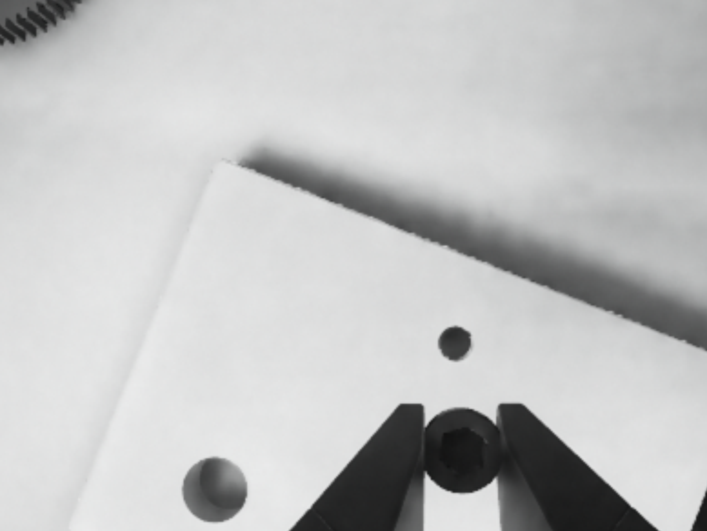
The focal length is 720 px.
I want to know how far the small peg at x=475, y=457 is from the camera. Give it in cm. 11.2 centimetres
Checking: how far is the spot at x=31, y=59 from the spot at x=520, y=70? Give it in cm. 13.8 centimetres
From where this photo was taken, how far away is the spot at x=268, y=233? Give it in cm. 19.3 centimetres
